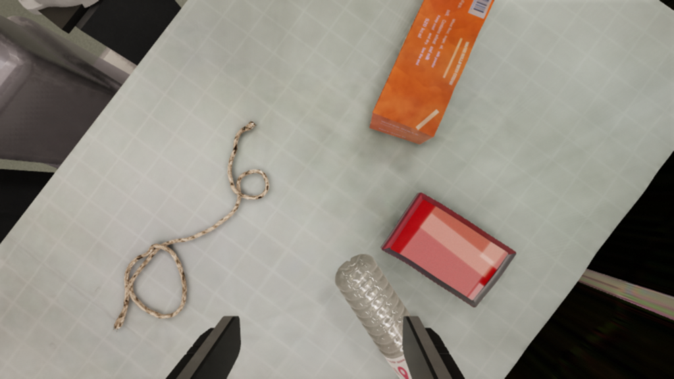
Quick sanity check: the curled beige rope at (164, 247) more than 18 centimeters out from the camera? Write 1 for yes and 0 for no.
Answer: 1
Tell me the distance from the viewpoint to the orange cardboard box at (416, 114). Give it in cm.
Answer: Somewhere near 27.6 centimeters.
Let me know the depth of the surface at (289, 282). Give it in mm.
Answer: I'd estimate 323 millimeters.
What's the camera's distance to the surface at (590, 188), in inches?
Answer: The depth is 12.6 inches.
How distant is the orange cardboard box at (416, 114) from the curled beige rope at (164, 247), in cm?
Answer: About 39.1 centimeters, straight-line.
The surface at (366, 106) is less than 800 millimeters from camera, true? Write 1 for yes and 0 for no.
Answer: 1
